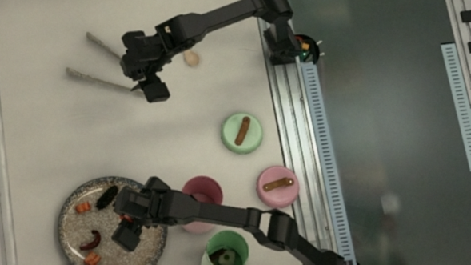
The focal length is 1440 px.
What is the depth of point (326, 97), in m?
3.791
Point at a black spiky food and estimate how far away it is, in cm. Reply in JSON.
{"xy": [105, 201], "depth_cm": 361.9}
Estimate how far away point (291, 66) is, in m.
3.817
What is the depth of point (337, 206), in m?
3.676
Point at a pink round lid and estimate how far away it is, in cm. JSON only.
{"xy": [269, 186], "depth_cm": 366.4}
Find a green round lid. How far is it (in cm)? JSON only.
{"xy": [233, 135], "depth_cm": 371.4}
